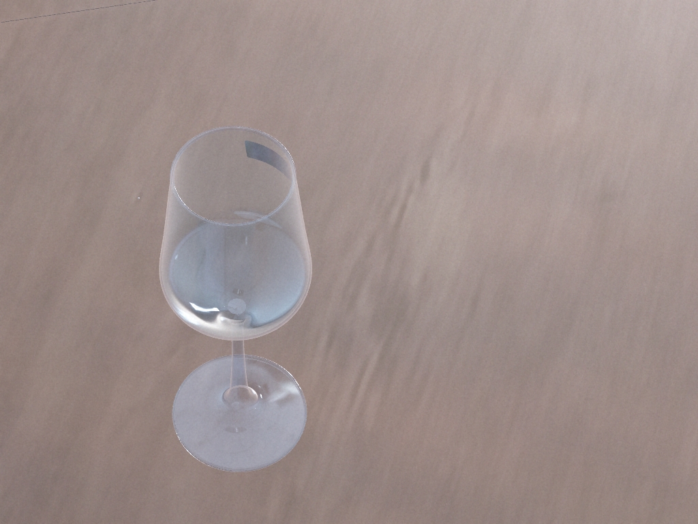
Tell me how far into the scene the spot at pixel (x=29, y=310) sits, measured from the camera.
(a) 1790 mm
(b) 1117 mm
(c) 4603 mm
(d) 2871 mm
b
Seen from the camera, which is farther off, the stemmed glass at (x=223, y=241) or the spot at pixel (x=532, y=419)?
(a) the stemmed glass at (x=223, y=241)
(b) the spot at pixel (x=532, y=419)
b
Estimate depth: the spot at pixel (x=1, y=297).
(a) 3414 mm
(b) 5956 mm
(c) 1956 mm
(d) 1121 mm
d
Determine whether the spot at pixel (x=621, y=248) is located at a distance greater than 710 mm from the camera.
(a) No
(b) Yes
b
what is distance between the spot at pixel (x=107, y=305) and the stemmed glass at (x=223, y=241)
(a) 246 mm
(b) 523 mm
a
